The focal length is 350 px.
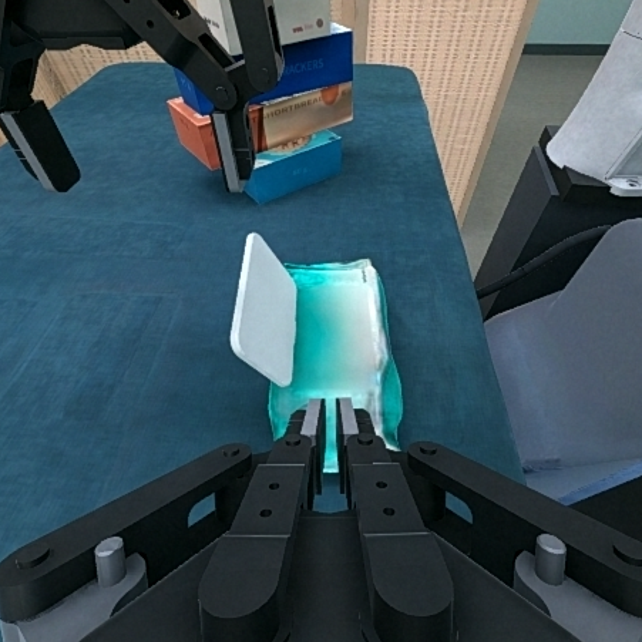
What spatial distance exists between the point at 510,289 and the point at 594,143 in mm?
244

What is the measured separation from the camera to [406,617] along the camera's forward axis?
0.159ft

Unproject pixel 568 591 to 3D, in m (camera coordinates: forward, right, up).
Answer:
(0.067, 0.047, -0.052)

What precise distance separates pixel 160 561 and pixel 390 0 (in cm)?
131.0

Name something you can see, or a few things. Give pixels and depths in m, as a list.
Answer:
- blue cookie box (266, 184): 0.454 m

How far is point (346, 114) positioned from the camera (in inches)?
19.53

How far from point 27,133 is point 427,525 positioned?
0.743 ft

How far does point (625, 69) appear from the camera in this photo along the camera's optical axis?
15.21 inches

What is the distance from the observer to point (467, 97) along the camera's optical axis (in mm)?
1135

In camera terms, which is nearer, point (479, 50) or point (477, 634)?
point (477, 634)

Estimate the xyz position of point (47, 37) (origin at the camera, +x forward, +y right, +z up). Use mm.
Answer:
(136, -104, 108)

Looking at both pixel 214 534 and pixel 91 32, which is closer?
pixel 214 534

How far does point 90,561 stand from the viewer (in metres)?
0.072

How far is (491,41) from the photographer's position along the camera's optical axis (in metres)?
1.019

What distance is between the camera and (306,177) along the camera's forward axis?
18.98 inches

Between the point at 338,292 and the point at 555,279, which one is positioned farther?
the point at 555,279

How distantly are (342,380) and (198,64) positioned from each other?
19.8cm

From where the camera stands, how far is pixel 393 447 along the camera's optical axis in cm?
24.8
